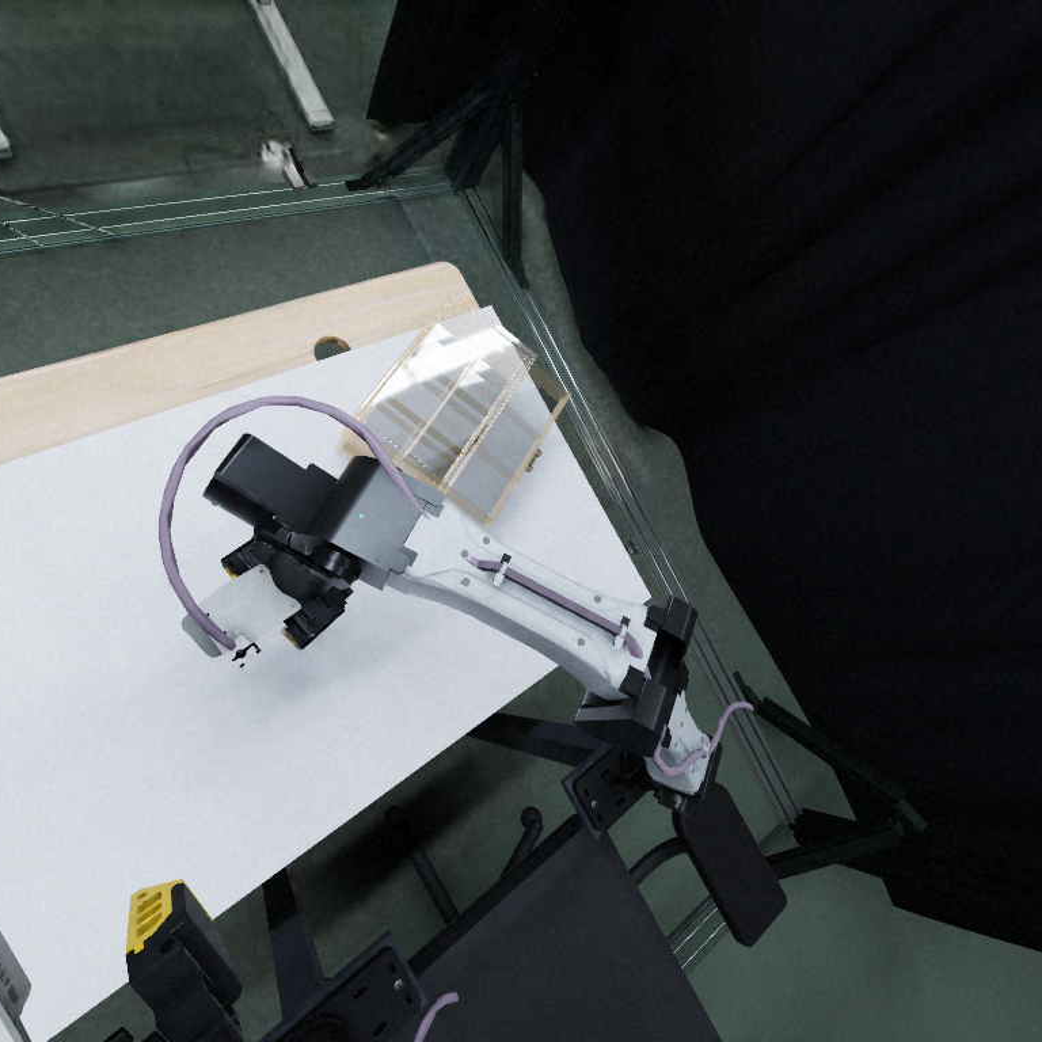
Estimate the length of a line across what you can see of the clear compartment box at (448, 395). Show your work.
Actual span ≈ 20.3 cm
Endpoints: (400, 357), (533, 462)
Span in pixels = √((533 − 400)² + (462 − 357)²) = 169 px
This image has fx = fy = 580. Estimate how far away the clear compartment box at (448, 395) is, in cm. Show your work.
Distance = focal length × actual span ÷ span in pixels = 580 × 20.3 ÷ 169 = 69.7 cm
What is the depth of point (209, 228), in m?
1.38
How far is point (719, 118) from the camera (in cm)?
118.0
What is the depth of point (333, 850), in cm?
117.3
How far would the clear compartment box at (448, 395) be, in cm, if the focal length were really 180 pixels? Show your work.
Distance = focal length × actual span ÷ span in pixels = 180 × 20.3 ÷ 169 = 21.6 cm
